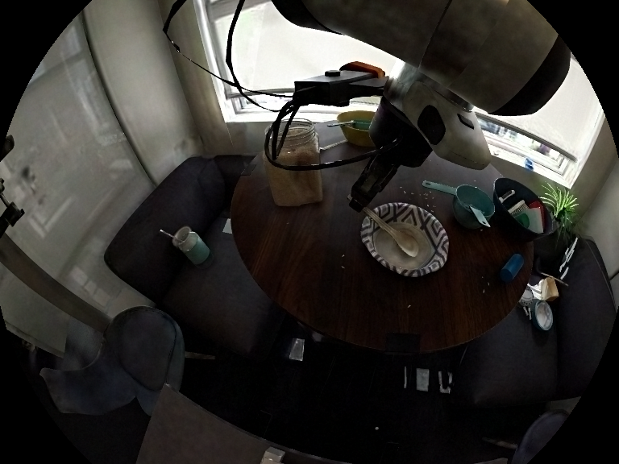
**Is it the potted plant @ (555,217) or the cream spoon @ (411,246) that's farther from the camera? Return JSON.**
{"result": "potted plant"}

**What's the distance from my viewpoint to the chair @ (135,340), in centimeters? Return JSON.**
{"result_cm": 84.2}

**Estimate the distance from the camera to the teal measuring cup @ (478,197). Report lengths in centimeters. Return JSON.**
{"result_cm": 36.2}

